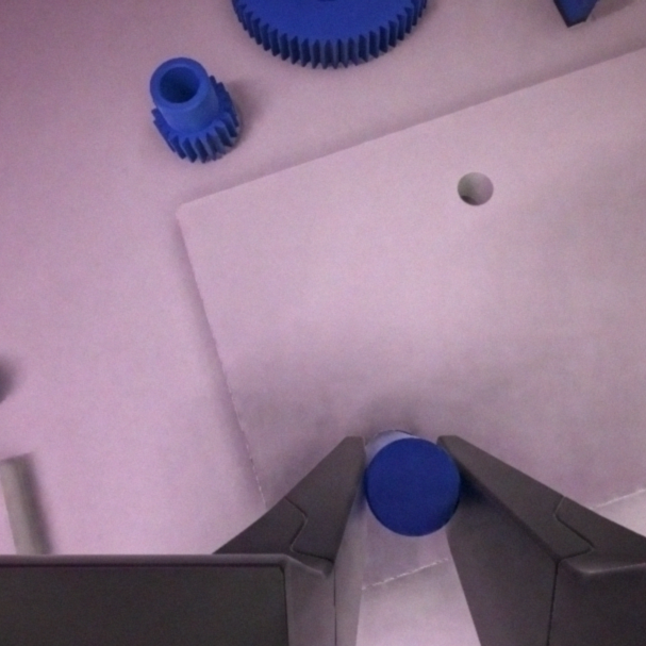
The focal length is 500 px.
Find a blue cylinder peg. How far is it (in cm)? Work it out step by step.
Position in the image: (402, 484)
Endpoints: (412, 435), (412, 536)
Span in the image = 536 - 435 = 101 px
Real span ≈ 1.6 cm
Depth = focal length · real span / span in the image = 500 · 1.6 / 101 = 7.9 cm
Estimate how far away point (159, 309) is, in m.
0.143
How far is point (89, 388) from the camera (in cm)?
14.0
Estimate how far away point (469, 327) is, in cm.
12.5
